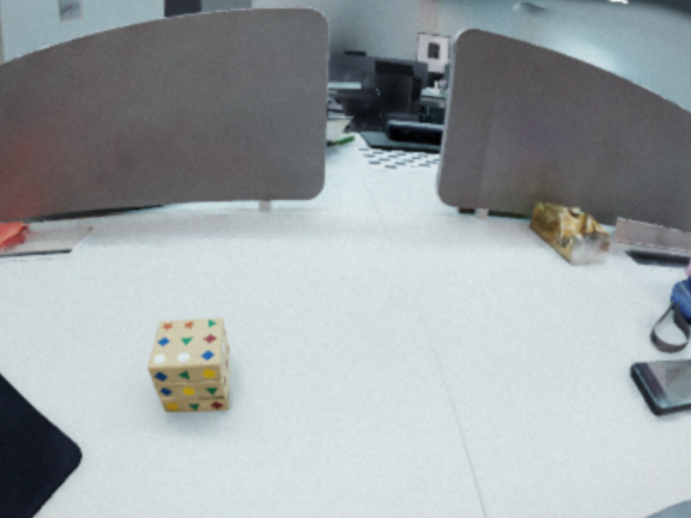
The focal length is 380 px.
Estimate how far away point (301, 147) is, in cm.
57.3
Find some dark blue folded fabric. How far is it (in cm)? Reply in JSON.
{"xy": [690, 305], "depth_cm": 41.1}
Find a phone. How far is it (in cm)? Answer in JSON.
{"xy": [666, 385], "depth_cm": 29.1}
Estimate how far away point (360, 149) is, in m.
1.02
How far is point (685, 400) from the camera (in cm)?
26.9
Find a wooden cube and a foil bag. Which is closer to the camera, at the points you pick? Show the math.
Wooden cube: at (187, 346), depth: about 28.7 cm
Foil bag: at (573, 240), depth: about 52.2 cm
Comparison: 28.7 < 52.2
Closer: wooden cube
